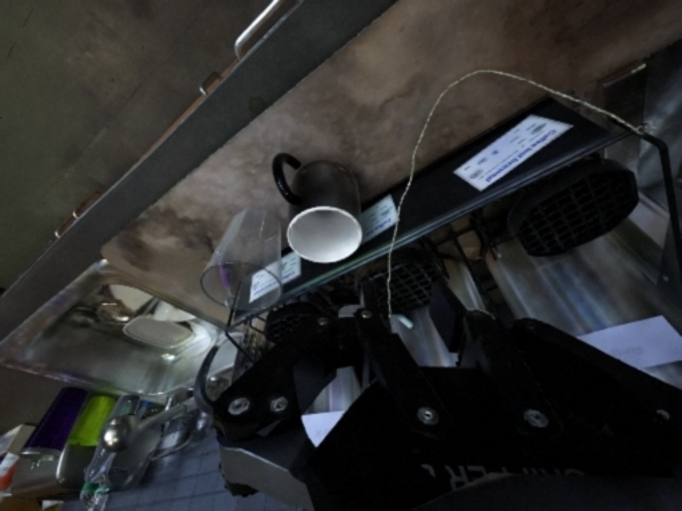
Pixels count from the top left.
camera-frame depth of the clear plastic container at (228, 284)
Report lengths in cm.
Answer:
38.3 cm, roughly.
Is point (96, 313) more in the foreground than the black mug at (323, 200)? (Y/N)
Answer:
N
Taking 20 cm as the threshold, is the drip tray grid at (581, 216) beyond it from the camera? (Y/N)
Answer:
Y
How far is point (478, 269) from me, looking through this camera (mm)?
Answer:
I'd say 522 mm.
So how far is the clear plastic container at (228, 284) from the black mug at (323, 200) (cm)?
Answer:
Around 18.2 cm, point to point.
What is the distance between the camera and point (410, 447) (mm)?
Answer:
It's about 68 mm away.
